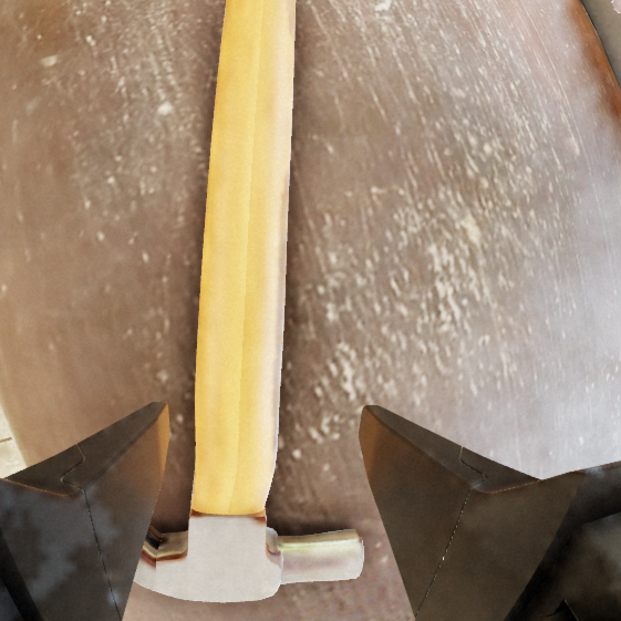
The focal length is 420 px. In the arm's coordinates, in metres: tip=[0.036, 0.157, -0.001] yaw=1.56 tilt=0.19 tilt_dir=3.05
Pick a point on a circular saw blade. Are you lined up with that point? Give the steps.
Circular saw blade: at (613, 34)
Where the gripper would land: (258, 388)
Offset right in the image ≈ 0.226 m
Offset up in the image ≈ 0.215 m
Image right, in the arm's axes = (cos(yaw), sin(yaw)) = (cos(1.56), sin(1.56)) = (0.011, 1.000)
Image up, in the arm's axes = (-sin(yaw), cos(yaw)) = (-1.000, 0.011)
Move = offset right × image right + offset up × image up = 0.226 × (0.011, 1.000) + 0.215 × (-1.000, 0.011) = (-0.213, 0.228) m
Goal = tip + move = (0.036, 0.157) + (-0.213, 0.228) = (-0.177, 0.385) m
Distance to move = √((-0.213)² + 0.228²) = 0.312 m
Lined up (within 0.02 m)? 0.312 ≥ 0.02, so no
